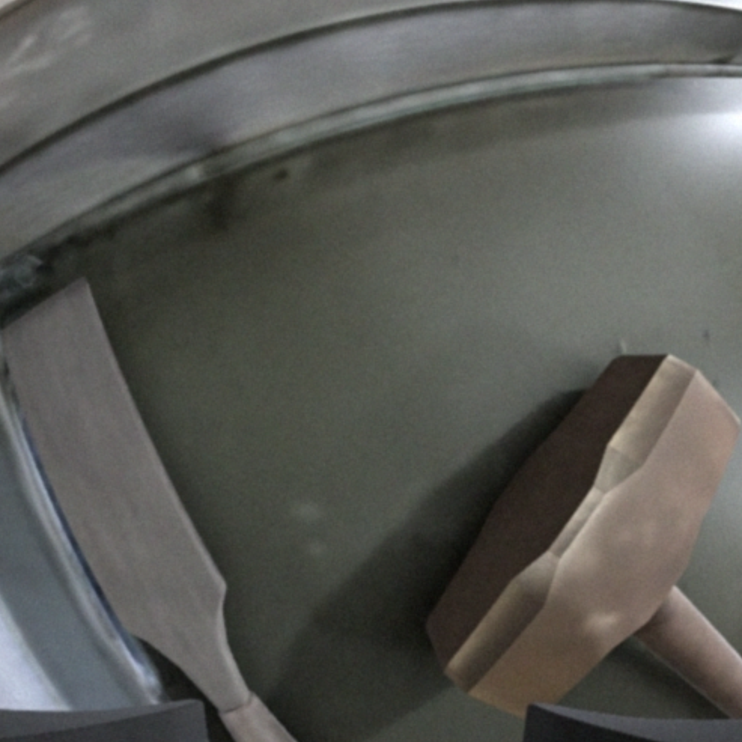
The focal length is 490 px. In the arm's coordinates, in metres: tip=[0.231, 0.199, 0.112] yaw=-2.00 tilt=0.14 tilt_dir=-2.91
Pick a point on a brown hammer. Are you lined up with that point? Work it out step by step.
Brown hammer: at (646, 422)
Spot straight below the gripper: (351, 617)
Offset right in the image: about 0.071 m
Offset up in the image: about 0.064 m
Image right, in the arm's axes = (cos(yaw), sin(yaw)) = (cos(-2.00), sin(-2.00)) = (-0.416, -0.909)
Image up, in the arm's axes = (-sin(yaw), cos(yaw)) = (0.909, -0.416)
Move = offset right * image right + offset up * image up = 0.071 * (-0.416, -0.909) + 0.064 * (0.909, -0.416) = (0.029, -0.091) m
Target = tip + move = (0.231, 0.199) + (0.029, -0.091) = (0.260, 0.108) m
Distance to move = sqrt(0.029^2 + (-0.091)^2) = 0.096 m
Lined up (within 0.02 m)? 0.096 >= 0.02, so no
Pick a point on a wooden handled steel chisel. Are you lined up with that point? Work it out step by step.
Wooden handled steel chisel: at (118, 455)
Spot straight below the gripper: (351, 617)
Offset right in the image: about -0.067 m
Offset up in the image: about 0.054 m
Image right, in the arm's axes = (cos(yaw), sin(yaw)) = (cos(-2.00), sin(-2.00)) = (-0.416, -0.909)
Image up, in the arm's axes = (-sin(yaw), cos(yaw)) = (0.909, -0.416)
Move = offset right * image right + offset up * image up = -0.067 * (-0.416, -0.909) + 0.054 * (0.909, -0.416) = (0.077, 0.038) m
Target = tip + move = (0.231, 0.199) + (0.077, 0.038) = (0.308, 0.237) m
Distance to move = sqrt(0.077^2 + 0.038^2) = 0.086 m
Lined up (within 0.02 m)? 0.086 >= 0.02, so no
